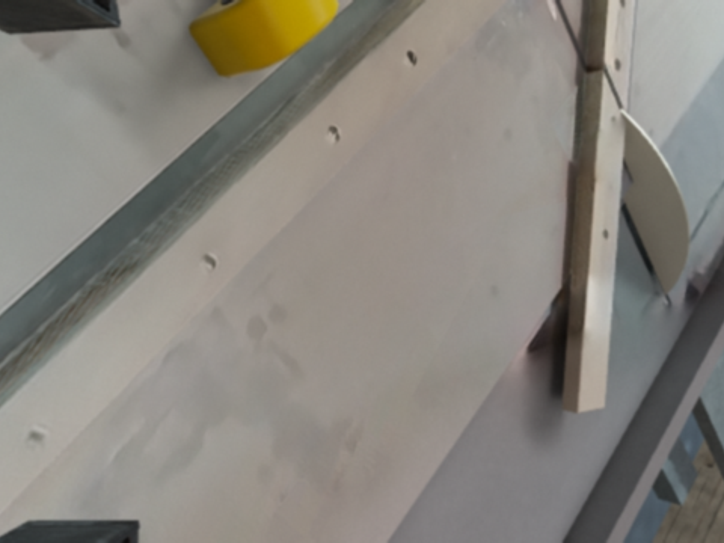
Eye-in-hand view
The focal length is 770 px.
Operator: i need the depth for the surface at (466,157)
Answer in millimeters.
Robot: 535 millimeters
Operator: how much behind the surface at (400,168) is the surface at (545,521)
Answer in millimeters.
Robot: 156 millimeters
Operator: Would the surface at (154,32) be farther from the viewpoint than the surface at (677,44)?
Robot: no
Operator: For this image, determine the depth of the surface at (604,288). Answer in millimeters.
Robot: 626 millimeters
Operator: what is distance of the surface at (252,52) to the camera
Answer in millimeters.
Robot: 358 millimeters
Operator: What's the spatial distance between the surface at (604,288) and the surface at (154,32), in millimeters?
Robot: 414 millimeters
